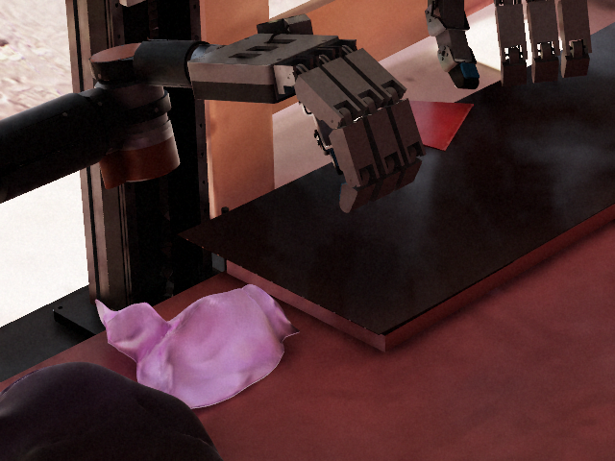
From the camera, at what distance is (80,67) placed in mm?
2567

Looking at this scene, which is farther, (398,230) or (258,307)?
(398,230)

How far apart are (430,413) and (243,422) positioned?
0.16m

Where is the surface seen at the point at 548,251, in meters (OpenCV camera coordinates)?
(0.230, 0.020, 1.996)

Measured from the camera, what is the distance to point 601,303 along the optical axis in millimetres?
1927

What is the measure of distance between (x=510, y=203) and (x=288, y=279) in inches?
10.28

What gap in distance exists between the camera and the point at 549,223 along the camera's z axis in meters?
2.02

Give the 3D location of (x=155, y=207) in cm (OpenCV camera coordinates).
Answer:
(-19.2, -2.9, 264.3)

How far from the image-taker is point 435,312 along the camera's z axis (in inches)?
74.61

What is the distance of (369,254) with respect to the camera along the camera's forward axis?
1.97 m

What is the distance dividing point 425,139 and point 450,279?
283 mm

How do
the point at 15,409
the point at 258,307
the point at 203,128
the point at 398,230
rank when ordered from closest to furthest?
the point at 15,409 → the point at 258,307 → the point at 398,230 → the point at 203,128

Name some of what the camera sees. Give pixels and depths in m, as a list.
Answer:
- crumpled rag (245, 336): 1.843 m

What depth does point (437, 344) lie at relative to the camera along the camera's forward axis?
6.137ft

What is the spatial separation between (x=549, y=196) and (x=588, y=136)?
0.457 feet

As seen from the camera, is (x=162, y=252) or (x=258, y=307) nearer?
(x=258, y=307)

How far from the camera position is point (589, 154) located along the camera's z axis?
7.033 feet

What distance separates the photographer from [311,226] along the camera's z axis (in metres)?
2.02
